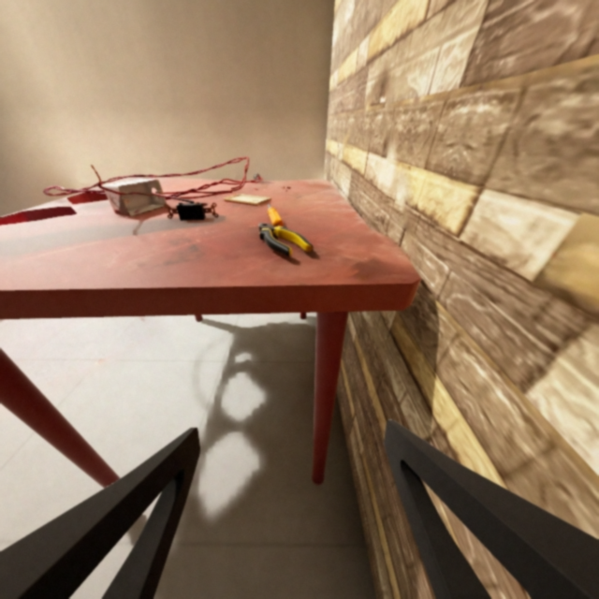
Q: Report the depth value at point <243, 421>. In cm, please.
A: 85 cm.
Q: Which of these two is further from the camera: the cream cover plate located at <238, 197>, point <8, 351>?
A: Point <8, 351>.
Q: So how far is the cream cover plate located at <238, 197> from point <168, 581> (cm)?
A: 100 cm.
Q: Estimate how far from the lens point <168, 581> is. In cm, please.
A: 54 cm.
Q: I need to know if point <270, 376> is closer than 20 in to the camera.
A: No.
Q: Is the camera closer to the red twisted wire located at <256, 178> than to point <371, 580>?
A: No.
